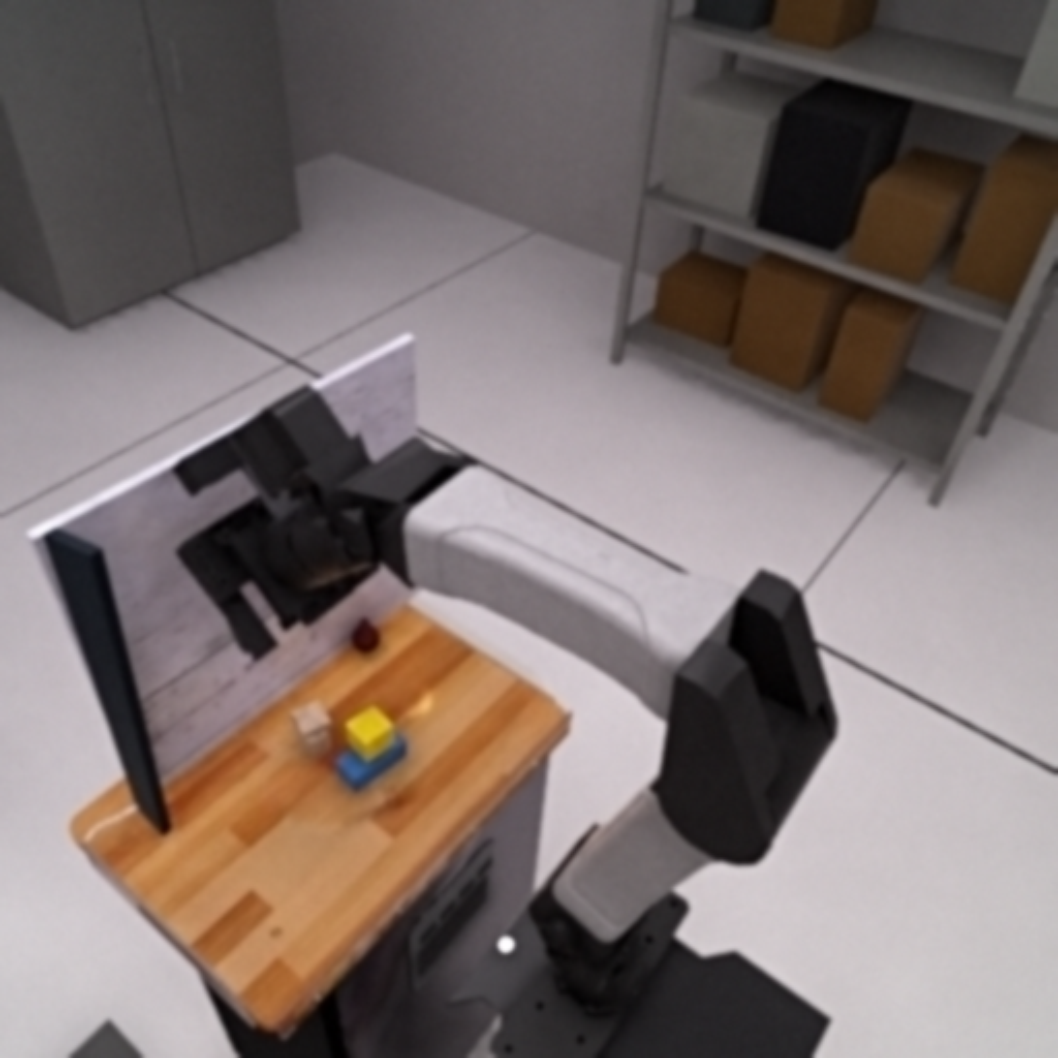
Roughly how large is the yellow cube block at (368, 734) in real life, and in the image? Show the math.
Physical size ≈ 4.2 cm
Edges: (352, 745), (389, 721)
Size in the image = √((389 - 352)² + (745 - 721)²) = 44 px
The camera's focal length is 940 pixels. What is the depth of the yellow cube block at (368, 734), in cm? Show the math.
Depth = focal length × physical size / size in the image = 940 × 4.2 / 44 = 89.7 cm
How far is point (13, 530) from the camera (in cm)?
219.6
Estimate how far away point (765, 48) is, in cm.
211.2
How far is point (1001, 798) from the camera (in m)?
1.801
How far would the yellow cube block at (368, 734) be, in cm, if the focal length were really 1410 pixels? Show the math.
Depth = focal length × physical size / size in the image = 1410 × 4.2 / 44 = 134.6 cm
